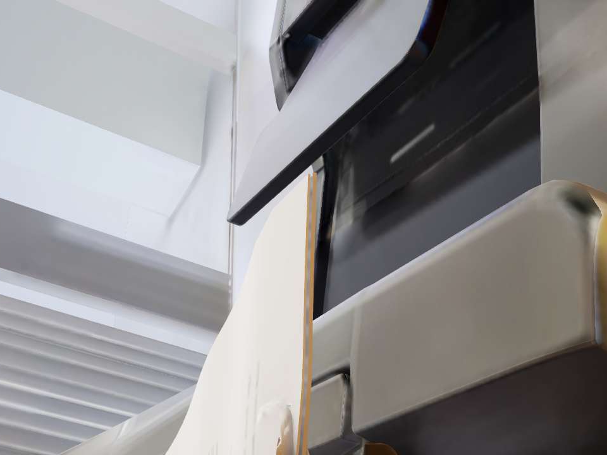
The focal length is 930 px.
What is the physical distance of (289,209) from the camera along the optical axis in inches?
4.60

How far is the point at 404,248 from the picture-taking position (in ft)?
1.985

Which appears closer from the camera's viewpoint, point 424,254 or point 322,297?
point 424,254

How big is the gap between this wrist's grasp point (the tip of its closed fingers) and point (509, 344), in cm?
11.1

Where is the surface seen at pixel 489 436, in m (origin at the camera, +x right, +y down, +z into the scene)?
(0.048, 0.054, 0.239)

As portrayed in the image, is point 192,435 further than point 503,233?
No

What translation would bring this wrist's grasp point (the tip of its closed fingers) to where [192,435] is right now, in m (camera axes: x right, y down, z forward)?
(-0.025, 0.011, 0.083)

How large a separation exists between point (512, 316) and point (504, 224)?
0.026 metres

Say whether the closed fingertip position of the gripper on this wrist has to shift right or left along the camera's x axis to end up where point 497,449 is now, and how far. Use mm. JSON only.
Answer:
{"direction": "right", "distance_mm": 49}

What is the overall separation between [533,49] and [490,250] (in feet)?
1.129

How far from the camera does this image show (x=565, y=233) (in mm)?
210

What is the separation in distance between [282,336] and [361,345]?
6.62 inches

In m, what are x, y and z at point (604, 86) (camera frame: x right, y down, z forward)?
(0.147, -0.069, 0.450)

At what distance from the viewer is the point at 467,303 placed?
23.4 cm

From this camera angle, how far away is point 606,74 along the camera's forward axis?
45.2cm

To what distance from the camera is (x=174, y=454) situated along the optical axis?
0.234m

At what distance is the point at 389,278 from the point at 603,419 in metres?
0.082

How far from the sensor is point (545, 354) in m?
0.202

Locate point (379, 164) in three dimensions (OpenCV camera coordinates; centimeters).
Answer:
(5.5, -4.6, 67.7)

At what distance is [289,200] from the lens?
0.386 feet

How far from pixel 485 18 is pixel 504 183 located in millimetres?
139

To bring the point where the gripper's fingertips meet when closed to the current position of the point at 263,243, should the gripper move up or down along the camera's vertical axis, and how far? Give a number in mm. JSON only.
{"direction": "up", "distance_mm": 30}

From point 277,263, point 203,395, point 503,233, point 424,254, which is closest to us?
point 277,263

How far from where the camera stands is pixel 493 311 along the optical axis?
0.732 feet

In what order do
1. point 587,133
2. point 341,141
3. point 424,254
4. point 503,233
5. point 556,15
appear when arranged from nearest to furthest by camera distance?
point 503,233 → point 424,254 → point 587,133 → point 556,15 → point 341,141
